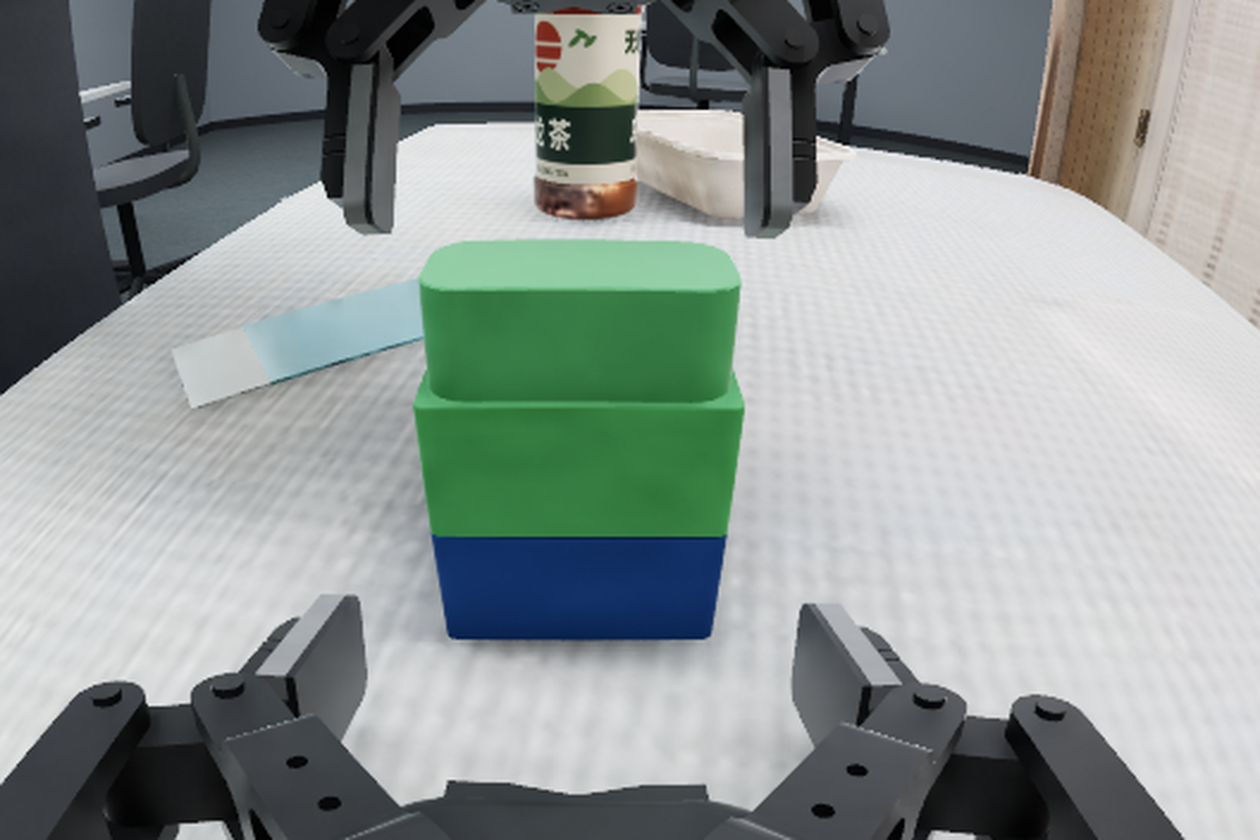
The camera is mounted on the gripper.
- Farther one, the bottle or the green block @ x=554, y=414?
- The bottle is further.
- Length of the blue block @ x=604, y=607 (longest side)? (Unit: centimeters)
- Maybe 6.2 cm.
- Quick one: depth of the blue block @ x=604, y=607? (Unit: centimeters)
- It's about 17.5 cm away.
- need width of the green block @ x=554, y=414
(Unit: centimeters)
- 6.3 cm or so.
